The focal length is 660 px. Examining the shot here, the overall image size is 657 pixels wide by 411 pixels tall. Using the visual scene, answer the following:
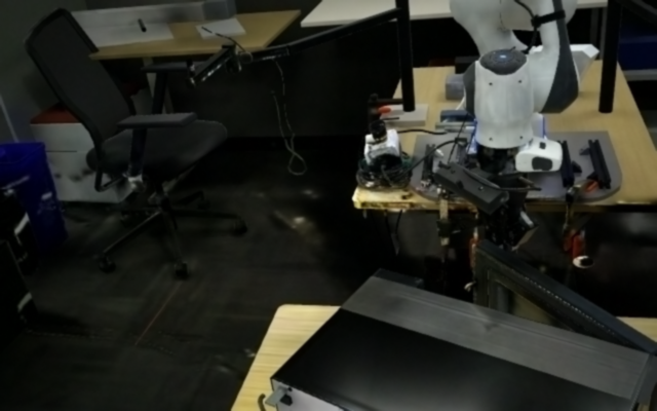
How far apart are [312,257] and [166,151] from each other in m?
0.753

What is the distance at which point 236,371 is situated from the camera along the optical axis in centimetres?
229.5

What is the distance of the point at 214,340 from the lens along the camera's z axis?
2456 millimetres

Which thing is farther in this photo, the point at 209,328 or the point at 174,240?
the point at 174,240

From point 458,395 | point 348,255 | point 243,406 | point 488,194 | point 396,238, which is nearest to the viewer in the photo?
point 458,395

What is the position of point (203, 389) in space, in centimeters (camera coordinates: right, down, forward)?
(-41.9, 62.0, 223.6)

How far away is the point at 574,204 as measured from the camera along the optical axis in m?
1.385

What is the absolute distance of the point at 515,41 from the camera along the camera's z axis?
54.52 inches

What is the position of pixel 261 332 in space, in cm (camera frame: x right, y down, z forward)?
(-24.9, 47.0, 246.3)

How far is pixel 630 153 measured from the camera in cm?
154.3

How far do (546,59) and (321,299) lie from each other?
1.691m

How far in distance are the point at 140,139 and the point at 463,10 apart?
4.647 feet

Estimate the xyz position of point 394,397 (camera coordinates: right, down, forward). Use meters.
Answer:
(0.085, 0.245, 0.850)

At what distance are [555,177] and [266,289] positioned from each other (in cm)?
150.2

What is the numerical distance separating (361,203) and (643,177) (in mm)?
613

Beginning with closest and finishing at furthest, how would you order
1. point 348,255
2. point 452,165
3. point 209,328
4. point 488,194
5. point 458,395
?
point 458,395, point 488,194, point 452,165, point 209,328, point 348,255

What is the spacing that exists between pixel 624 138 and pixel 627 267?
1075 mm

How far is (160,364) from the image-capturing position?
237.8cm

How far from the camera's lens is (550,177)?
1.464 m

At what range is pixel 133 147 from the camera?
2.430m

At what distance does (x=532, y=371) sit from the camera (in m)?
0.859

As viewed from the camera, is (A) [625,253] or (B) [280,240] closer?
(A) [625,253]

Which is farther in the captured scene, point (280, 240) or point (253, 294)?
point (280, 240)
